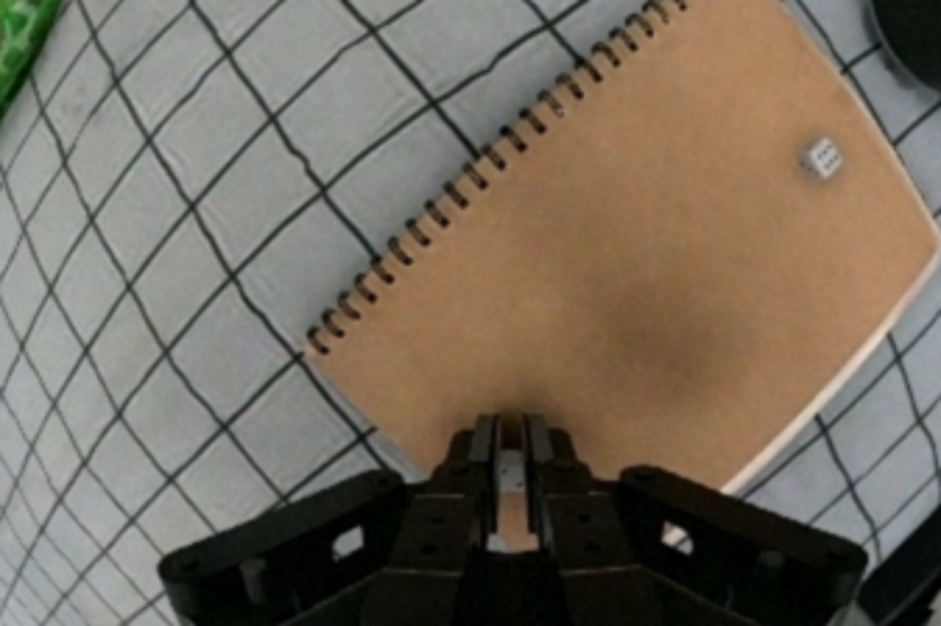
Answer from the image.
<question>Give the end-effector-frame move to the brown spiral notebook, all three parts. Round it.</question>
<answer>Right 3 cm; up 6 cm; forward 1 cm</answer>
